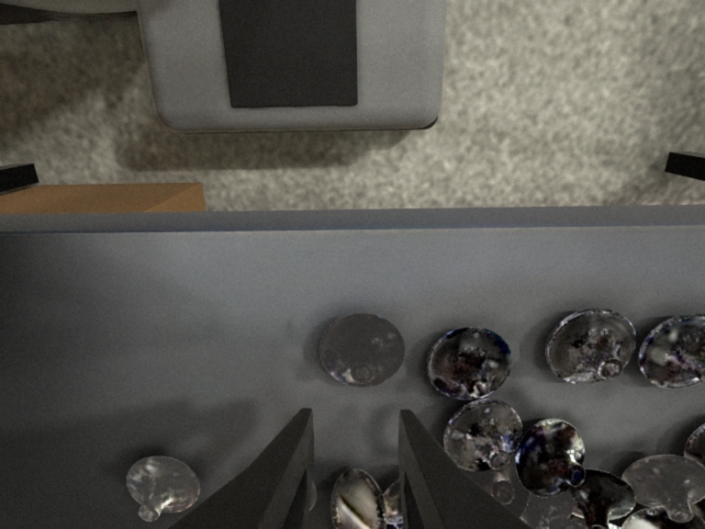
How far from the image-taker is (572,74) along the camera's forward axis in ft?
2.658

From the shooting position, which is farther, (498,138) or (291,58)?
(498,138)

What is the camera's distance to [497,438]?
0.149m

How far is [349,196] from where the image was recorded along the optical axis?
90.5 cm

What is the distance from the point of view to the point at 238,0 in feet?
1.994

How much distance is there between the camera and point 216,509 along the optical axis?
0.064 meters

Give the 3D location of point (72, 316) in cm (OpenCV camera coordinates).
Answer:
(-10.2, 1.9, 15.4)

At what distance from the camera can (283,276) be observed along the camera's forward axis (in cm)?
14.6

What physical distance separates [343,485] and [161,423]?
0.078m

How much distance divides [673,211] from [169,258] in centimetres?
17.8

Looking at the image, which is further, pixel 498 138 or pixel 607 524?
pixel 498 138

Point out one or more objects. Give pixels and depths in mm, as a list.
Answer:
- loose knob [358, 335]: 144 mm

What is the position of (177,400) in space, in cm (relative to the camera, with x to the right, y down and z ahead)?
(-6.9, 5.4, 16.7)

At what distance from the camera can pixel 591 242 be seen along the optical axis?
140mm

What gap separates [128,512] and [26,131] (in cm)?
97.1

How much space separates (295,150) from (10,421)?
2.502 ft

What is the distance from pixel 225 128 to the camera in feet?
2.279

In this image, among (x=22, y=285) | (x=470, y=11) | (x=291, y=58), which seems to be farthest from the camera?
(x=470, y=11)
